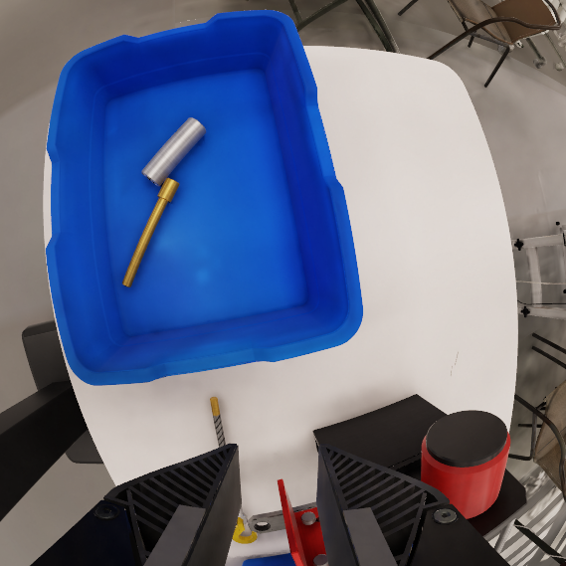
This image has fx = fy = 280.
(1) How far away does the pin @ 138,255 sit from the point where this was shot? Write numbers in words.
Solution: nine inches
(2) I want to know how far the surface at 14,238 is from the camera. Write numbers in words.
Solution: thirty-four inches
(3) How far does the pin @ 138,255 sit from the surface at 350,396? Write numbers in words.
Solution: ten inches
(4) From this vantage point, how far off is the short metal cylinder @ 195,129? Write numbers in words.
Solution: nine inches
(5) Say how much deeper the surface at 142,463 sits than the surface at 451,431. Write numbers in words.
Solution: four inches
